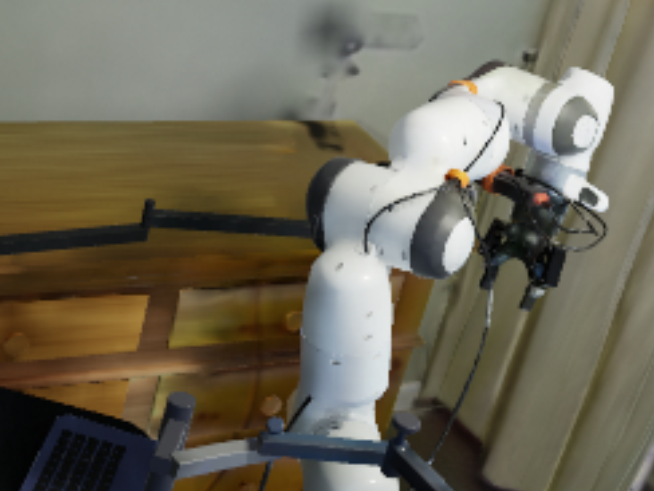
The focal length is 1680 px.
Question: Which is closer: the surface at <419, 202>, the surface at <376, 46>? Return JSON.
Answer: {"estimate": "surface at <419, 202>"}

Question: How far does the surface at <247, 170> lie from the point of view of this shot, in feet? Return JSON.
Answer: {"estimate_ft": 11.2}

Question: From where this photo was taken, how far away is the chest drawer at <213, 312>, in feet? Return JSON.
Answer: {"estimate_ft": 10.4}

Question: Quick one: depth of the surface at <156, 148>, in feet? Return JSON.
Answer: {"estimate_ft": 11.1}

Question: Need depth of the surface at <237, 97> from the camera. [feet] Return JSON.
Answer: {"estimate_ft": 11.9}

Question: Give the depth of the surface at <272, 194> relative to the camera. [feet] Return JSON.
Answer: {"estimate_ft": 10.9}

